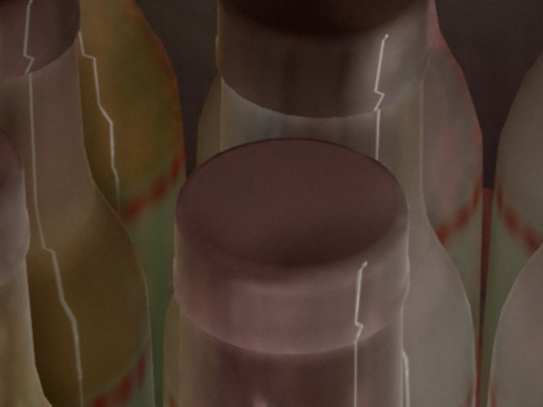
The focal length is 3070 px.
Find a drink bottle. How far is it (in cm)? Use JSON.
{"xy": [289, 222], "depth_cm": 51.1}
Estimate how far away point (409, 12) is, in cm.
56.4
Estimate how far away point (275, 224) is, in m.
0.511
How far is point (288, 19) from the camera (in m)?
0.560
